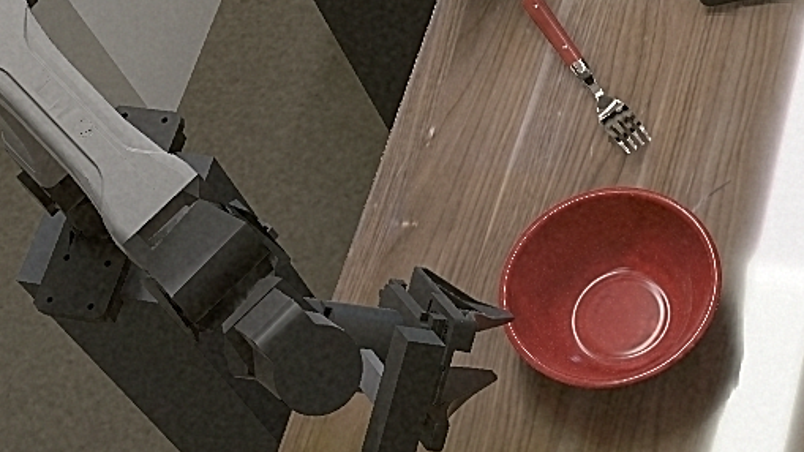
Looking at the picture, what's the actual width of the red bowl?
About 0.5 ft
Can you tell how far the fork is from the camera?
About 5.6 ft
